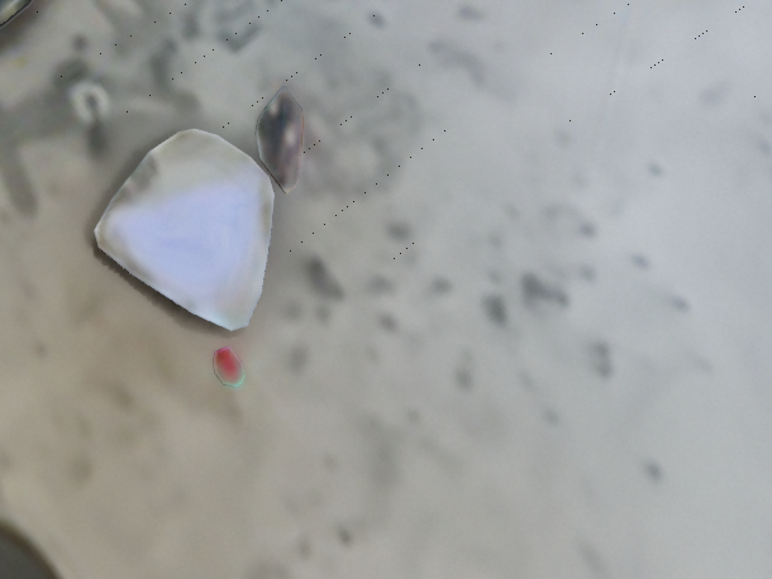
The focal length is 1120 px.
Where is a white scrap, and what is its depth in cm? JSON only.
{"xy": [204, 240], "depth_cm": 15.5}
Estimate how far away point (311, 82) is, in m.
0.163
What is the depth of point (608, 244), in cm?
16.3
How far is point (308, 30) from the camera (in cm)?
16.4
